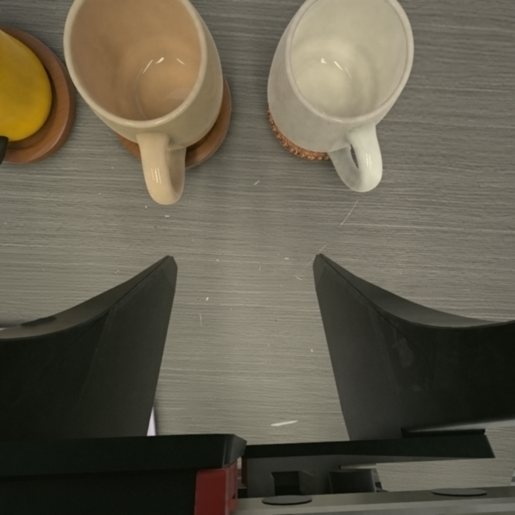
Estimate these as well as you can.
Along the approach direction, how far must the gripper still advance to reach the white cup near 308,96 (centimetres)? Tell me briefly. 17.5cm ahead.
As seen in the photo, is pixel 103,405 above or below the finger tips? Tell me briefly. Pixel 103,405 appears below the finger tips in the photo.
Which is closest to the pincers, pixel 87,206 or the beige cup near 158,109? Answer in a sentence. Closer one's the beige cup near 158,109.
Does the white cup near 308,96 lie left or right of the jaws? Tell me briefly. Right, I think.
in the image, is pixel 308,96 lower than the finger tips No.
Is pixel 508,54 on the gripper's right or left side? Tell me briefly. Right.
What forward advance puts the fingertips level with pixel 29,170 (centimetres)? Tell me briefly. 14.6cm or so.
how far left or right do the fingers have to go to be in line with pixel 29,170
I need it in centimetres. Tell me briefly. Best guess: 20.2cm to the left.
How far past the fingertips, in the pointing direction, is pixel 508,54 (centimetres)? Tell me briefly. About 21.1cm along the axis.
